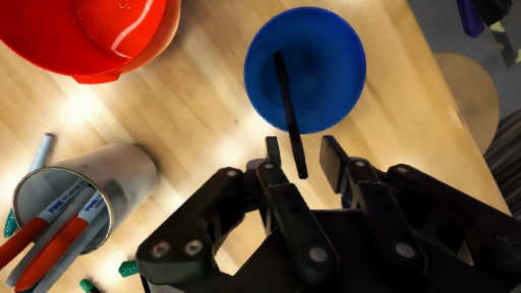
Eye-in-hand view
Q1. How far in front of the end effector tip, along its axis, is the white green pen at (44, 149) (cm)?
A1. 9.7 centimeters

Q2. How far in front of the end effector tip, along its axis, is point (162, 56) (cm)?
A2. 12.1 centimeters

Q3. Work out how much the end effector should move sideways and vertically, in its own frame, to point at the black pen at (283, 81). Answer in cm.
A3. left: 0.4 centimeters; up: 3.3 centimeters

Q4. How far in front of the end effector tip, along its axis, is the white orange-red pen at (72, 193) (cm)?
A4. 3.5 centimeters

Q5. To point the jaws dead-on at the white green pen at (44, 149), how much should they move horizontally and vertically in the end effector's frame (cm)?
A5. left: 25.4 centimeters; down: 4.5 centimeters

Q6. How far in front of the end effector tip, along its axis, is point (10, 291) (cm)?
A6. 6.7 centimeters

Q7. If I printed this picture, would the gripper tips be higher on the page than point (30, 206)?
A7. yes

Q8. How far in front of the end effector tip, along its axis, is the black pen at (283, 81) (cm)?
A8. 5.7 centimeters

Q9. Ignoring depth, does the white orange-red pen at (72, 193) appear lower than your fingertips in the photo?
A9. yes

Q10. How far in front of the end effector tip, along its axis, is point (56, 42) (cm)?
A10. 8.7 centimeters

